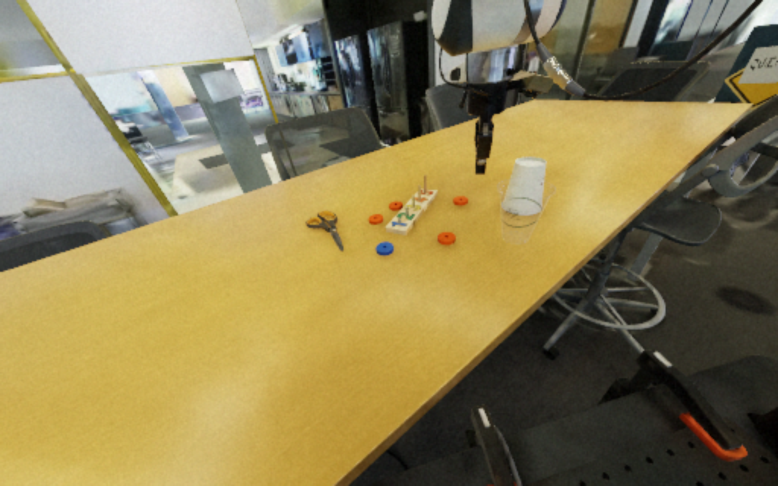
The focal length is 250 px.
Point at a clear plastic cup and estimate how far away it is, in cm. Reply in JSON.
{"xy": [532, 202], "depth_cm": 42.6}
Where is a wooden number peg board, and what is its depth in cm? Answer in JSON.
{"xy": [420, 199], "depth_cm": 67.5}
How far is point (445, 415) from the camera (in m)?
1.149
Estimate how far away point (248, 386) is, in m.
0.333
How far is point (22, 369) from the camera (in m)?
0.399
